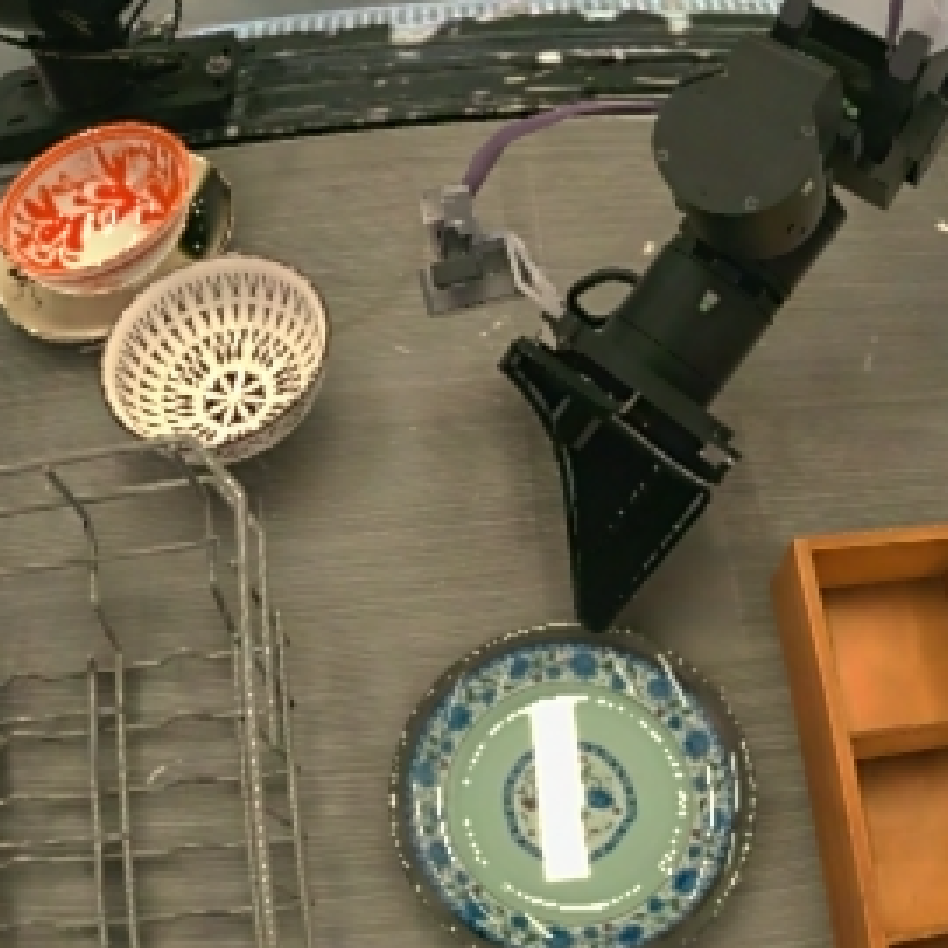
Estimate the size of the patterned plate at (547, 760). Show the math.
Physical size: about 15.3 cm
Edges: (444, 672), (702, 930)
Size in pixels = sqrt((702 - 444)^2 + (930 - 672)^2) = 365 px
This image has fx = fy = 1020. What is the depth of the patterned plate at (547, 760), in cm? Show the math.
Distance from the camera = focal length * physical size / size in pixels = 1020 * 15.3 / 365 = 42.8 cm
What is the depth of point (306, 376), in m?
0.482
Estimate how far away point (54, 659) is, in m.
0.443
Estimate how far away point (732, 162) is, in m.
0.322
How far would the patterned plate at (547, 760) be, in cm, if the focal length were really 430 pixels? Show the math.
Distance from the camera = focal length * physical size / size in pixels = 430 * 15.3 / 365 = 18.0 cm
